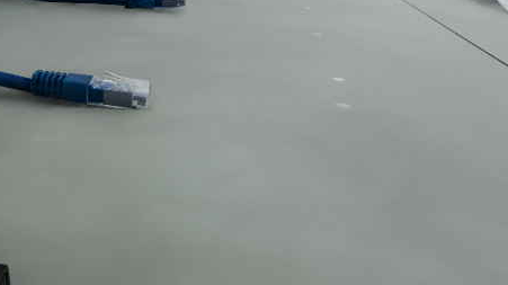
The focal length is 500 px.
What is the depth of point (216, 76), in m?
0.227
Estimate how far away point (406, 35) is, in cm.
33.7
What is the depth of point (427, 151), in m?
0.168
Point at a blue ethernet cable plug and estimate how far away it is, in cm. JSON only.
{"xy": [72, 85], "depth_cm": 17.9}
